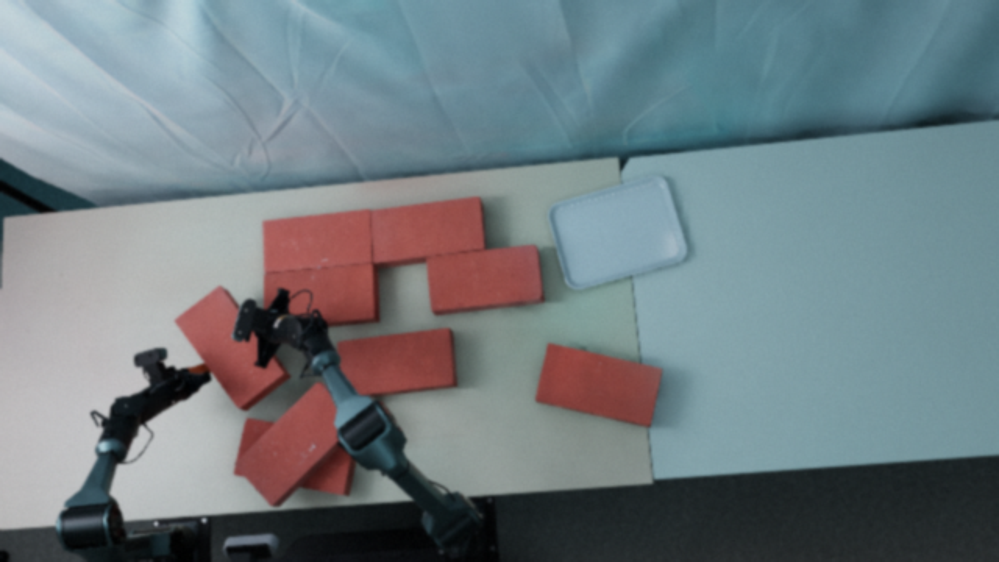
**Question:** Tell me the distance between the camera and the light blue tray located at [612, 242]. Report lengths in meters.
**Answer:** 2.38 meters.

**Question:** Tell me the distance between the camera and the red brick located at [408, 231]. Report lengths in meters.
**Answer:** 2.39 meters.

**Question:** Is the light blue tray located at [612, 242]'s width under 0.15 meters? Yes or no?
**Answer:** No.

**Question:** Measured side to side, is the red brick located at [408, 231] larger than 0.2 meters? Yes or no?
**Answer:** No.

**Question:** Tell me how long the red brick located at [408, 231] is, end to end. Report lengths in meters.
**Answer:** 0.25 meters.

